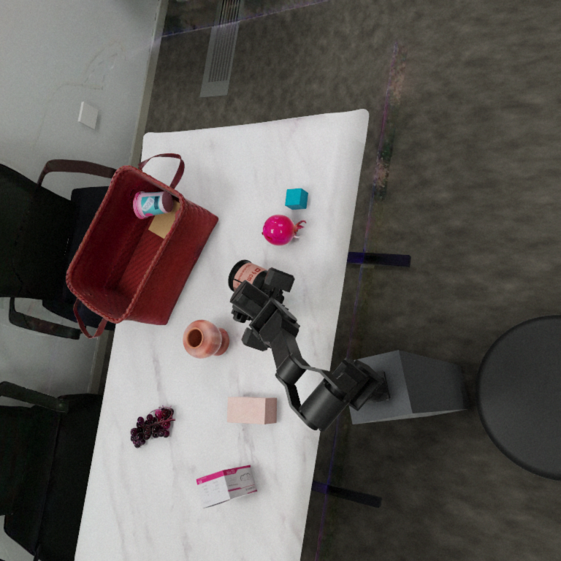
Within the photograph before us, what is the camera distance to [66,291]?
223.7cm

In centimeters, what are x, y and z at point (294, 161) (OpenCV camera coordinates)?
(3.5, -30.4, 154.2)

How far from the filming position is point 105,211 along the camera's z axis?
1597 millimetres

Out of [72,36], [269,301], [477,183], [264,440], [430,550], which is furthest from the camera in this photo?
[72,36]

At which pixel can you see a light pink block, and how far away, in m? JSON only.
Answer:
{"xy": [242, 411], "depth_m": 1.418}

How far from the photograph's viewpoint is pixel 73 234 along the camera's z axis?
7.465 ft

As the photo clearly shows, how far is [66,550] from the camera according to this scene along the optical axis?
6.649 feet

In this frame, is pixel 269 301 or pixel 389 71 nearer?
pixel 269 301

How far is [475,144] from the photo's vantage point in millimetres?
2067

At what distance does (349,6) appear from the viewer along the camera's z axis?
7.856 feet

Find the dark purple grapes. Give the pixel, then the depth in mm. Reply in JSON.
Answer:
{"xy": [147, 426], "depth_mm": 1560}

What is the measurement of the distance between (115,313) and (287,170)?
0.578 metres

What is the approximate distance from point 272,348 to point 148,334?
25.23 inches

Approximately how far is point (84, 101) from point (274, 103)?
779mm

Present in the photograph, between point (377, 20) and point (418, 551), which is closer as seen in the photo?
point (418, 551)

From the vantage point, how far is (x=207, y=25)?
2722mm

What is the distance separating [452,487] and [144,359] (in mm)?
1054

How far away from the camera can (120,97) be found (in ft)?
8.679

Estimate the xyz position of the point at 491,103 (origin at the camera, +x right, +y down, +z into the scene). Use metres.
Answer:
(0.724, -0.609, 2.067)

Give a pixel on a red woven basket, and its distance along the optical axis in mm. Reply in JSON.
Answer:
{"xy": [106, 279], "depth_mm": 1695}
